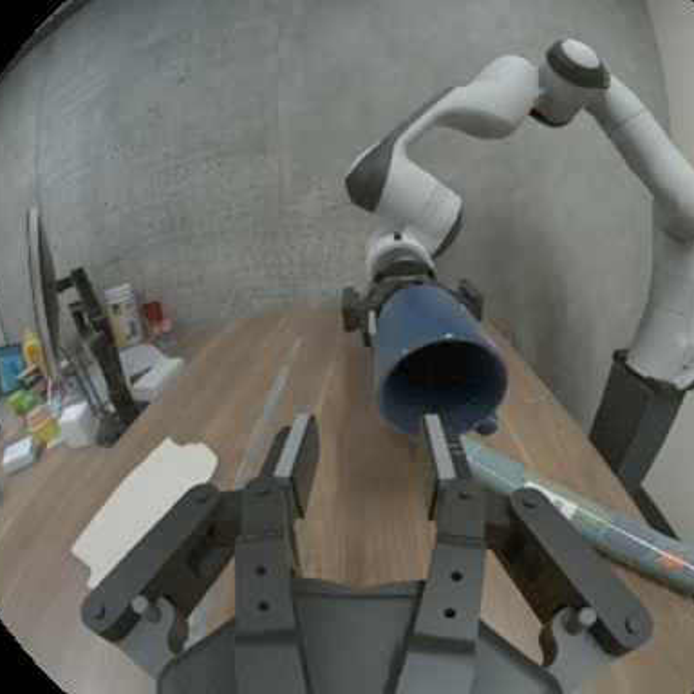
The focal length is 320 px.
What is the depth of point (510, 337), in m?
1.03
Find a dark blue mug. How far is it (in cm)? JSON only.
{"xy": [409, 375], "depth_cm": 26.5}
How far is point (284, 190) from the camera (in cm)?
82.8
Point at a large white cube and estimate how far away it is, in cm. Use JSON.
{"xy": [78, 420], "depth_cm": 41.9}
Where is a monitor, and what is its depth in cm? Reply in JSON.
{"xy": [40, 300], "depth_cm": 40.2}
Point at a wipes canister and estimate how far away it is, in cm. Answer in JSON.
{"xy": [116, 302], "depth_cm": 84.1}
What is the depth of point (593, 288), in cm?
95.8
